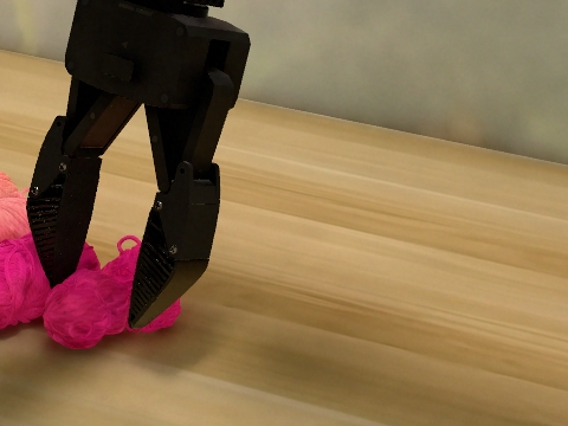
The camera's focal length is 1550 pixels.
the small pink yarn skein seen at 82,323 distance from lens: 834 millimetres
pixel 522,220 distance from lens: 1047 millimetres
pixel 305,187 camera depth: 1073 millimetres
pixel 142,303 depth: 819 millimetres
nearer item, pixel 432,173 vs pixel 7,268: pixel 7,268
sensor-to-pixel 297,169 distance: 1102 millimetres
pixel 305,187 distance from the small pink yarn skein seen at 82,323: 280 millimetres
